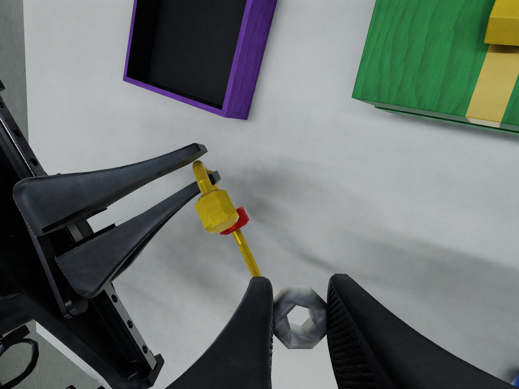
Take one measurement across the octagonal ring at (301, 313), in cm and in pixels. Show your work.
Real size ≈ 1.9 cm
Endpoints: (301, 285), (301, 348)
Apparent size = 348 - 285 = 63 px
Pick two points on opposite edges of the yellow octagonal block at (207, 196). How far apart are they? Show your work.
Real size ≈ 1.1 cm
Endpoints: (196, 202), (222, 189)
Apparent size = sqrt((222 - 196)^2 + (202 - 189)^2) = 29 px
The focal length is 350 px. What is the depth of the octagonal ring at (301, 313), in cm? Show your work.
Depth = focal length * real size / apparent size = 350 * 1.9 / 63 = 10.6 cm
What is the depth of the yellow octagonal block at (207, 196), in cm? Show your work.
Depth = focal length * real size / apparent size = 350 * 1.1 / 29 = 13.3 cm
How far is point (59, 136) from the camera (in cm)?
37.1
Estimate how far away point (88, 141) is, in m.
0.34
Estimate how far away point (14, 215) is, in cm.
15.2
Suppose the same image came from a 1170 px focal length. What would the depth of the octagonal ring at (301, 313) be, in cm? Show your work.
Depth = focal length * real size / apparent size = 1170 * 1.9 / 63 = 35.3 cm
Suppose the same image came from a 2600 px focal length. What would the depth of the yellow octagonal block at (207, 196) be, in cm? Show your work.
Depth = focal length * real size / apparent size = 2600 * 1.1 / 29 = 98.6 cm
